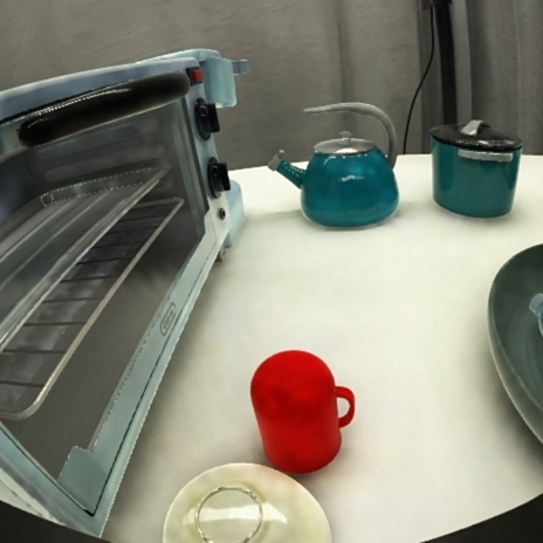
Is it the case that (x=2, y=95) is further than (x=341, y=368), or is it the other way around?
(x=341, y=368)

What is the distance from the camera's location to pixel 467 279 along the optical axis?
301mm

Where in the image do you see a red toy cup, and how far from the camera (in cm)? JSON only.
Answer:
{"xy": [279, 393], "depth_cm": 15.8}

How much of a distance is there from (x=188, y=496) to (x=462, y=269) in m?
0.29

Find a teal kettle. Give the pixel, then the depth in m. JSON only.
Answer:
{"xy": [366, 174], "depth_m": 0.391}

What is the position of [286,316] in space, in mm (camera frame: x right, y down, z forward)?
(11, 35, 296)

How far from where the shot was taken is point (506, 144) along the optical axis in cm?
34.4

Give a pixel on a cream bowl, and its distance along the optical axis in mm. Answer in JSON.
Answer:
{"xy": [221, 517], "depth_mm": 130}

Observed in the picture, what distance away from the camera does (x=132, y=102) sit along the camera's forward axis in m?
0.13

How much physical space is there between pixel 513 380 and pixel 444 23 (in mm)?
614

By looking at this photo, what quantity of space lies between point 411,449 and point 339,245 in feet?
0.77

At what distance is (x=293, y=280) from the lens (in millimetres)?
339

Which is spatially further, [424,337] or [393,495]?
[424,337]

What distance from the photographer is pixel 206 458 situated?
196 millimetres

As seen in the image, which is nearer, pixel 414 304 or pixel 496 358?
pixel 496 358

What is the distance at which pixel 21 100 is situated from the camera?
0.370ft

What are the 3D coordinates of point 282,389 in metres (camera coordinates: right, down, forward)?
(0.005, 0.050, 0.159)

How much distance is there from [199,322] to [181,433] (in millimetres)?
109

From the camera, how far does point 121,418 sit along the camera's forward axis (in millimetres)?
167

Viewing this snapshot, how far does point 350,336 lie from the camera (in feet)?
0.87
